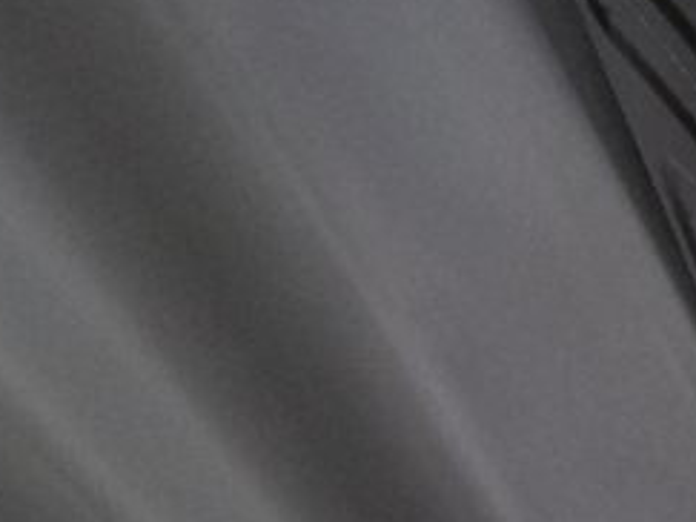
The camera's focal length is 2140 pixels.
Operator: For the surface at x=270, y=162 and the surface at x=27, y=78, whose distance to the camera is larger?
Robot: surface at x=270, y=162
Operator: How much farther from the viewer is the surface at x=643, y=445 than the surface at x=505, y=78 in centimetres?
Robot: 23.8
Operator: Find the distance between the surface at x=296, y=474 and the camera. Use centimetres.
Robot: 112.9
